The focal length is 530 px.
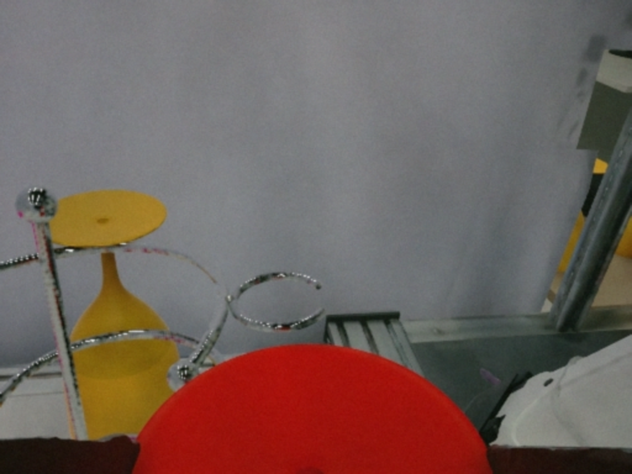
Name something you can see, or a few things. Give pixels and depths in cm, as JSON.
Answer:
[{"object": "silver round-based rack", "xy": [30, 205], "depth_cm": 19.1}]

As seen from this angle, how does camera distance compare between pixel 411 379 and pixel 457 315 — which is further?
pixel 457 315

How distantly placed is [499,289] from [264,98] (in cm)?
39.2

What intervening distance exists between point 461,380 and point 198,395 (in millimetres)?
499

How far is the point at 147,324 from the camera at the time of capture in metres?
0.356

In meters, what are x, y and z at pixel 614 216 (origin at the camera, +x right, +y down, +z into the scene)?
(0.325, -0.022, 0.582)

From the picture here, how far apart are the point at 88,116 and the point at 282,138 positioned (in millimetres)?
175

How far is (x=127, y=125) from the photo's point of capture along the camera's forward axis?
0.482 metres

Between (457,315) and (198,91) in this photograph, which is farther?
(457,315)

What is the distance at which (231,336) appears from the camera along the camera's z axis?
0.634 m

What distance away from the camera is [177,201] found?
530mm

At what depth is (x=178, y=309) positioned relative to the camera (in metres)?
0.598

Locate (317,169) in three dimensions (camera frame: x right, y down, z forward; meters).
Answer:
(0.002, -0.069, 0.543)

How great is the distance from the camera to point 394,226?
599 mm

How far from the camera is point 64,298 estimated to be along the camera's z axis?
22.11 inches

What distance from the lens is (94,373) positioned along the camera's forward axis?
340 millimetres

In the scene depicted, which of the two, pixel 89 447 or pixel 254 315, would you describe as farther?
pixel 254 315

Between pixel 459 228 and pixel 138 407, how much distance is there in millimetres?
408
